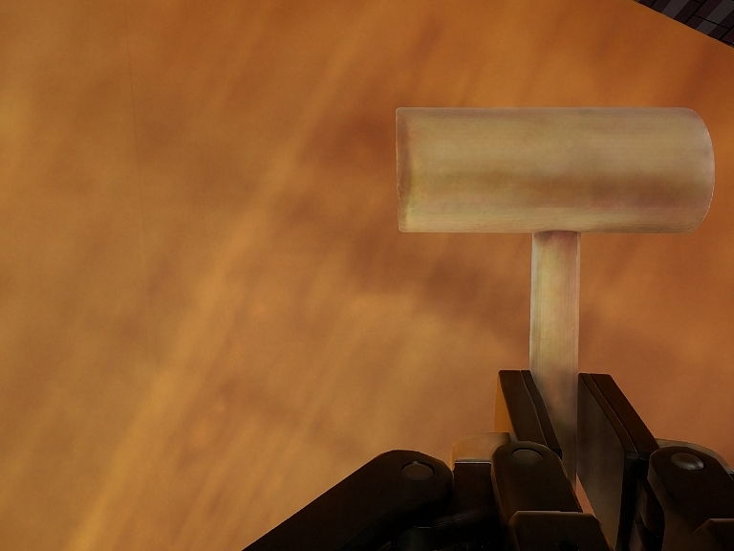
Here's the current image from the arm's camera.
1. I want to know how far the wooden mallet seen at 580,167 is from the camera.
Approximately 0.145 meters
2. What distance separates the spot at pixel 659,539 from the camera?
Approximately 0.123 meters
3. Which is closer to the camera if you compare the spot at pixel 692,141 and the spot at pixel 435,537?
The spot at pixel 435,537
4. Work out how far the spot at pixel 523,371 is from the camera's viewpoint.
Approximately 0.160 meters
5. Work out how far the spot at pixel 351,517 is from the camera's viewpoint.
Approximately 0.102 meters
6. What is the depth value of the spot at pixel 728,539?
Approximately 0.092 meters
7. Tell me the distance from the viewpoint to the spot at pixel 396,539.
Approximately 0.112 meters
